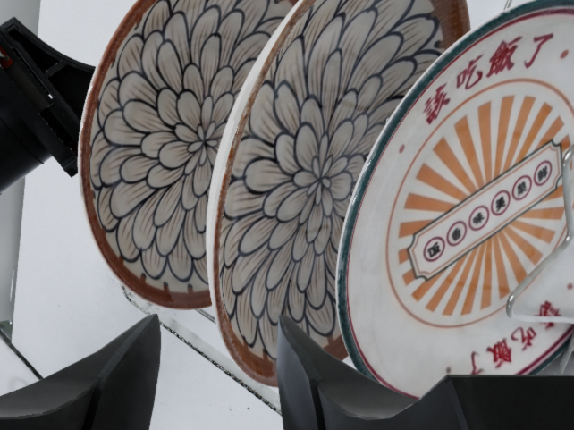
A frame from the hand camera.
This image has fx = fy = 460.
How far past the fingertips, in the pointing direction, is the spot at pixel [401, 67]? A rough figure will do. 0.15 m
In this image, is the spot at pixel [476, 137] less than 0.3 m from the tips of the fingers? yes
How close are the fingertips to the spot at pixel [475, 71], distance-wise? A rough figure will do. 0.13 m
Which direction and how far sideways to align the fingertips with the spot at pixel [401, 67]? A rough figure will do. 0.10 m right
